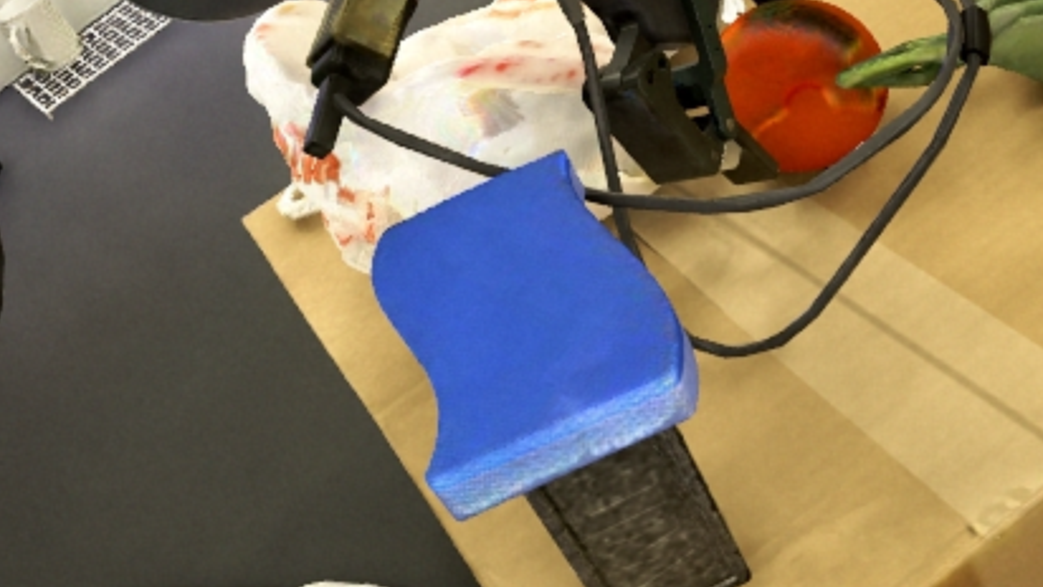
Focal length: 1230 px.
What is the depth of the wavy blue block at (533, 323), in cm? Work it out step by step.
True span ≈ 6.4 cm
Endpoints: (428, 372), (647, 272)
Span in pixels = √((647 - 428)² + (372 - 272)²) = 241 px
Distance from the camera = focal length × true span / span in pixels = 1230 × 6.4 / 241 = 32.7 cm
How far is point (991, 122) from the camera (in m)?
0.532
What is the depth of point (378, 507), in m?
0.894
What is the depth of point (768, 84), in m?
0.520
